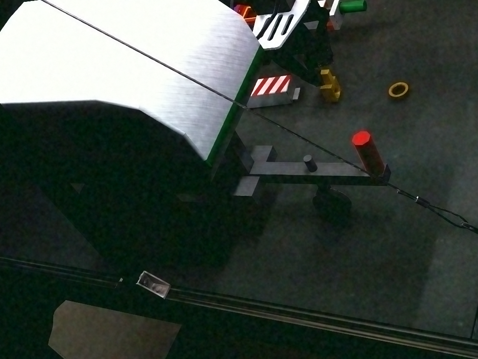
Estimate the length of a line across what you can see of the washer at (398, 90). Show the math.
Actual size ≈ 2.5 cm
Edge pixels: (389, 95), (408, 86)
Size in the image = sqrt((408 - 389)^2 + (95 - 86)^2) = 21 px
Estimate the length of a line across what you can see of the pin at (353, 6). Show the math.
Actual size ≈ 3.6 cm
Edge pixels: (339, 8), (366, 5)
Size in the image = sqrt((366 - 339)^2 + (8 - 5)^2) = 27 px
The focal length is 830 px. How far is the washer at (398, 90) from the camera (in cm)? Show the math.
Depth = focal length * actual size / size in the image = 830 * 2.5 / 21 = 98.8 cm
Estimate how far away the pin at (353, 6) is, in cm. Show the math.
Depth = focal length * actual size / size in the image = 830 * 3.6 / 27 = 110.7 cm
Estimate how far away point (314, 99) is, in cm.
109.2
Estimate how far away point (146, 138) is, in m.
0.801
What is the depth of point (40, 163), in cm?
82.1
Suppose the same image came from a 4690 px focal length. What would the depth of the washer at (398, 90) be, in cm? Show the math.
Depth = focal length * actual size / size in the image = 4690 * 2.5 / 21 = 558.3 cm
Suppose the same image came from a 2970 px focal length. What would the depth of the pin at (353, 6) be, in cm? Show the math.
Depth = focal length * actual size / size in the image = 2970 * 3.6 / 27 = 396.0 cm
